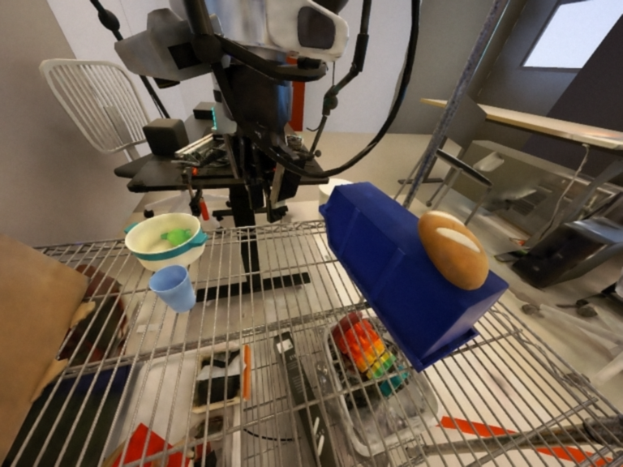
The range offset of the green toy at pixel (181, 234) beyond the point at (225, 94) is 32.0cm.
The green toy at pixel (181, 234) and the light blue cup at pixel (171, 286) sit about 13.5cm from each other.
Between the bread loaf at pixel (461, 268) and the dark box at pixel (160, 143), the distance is 91.6cm.
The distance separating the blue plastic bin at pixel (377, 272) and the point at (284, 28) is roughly 32.8cm.
